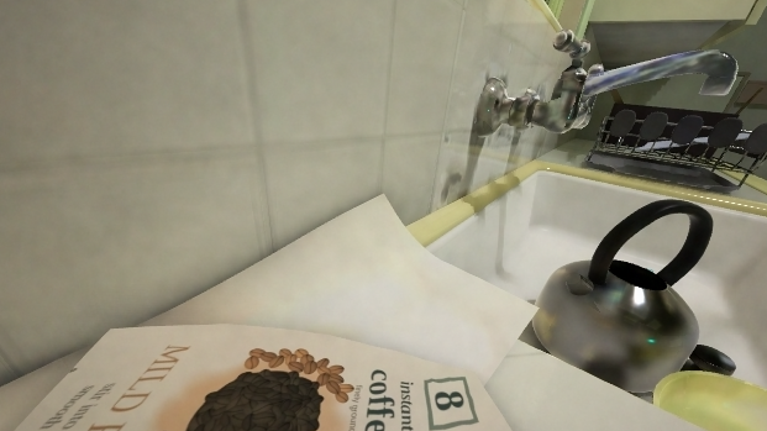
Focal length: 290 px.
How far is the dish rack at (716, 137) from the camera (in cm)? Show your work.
Real size ≈ 14.7 cm
Opposite edges: (679, 186), (687, 116)
Apparent size = sqrt((687 - 679)^2 + (186 - 116)^2) = 70 px
Depth = focal length * real size / apparent size = 290 * 14.7 / 70 = 60.9 cm
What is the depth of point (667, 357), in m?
0.336
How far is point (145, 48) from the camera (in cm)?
10.5
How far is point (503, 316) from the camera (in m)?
0.192
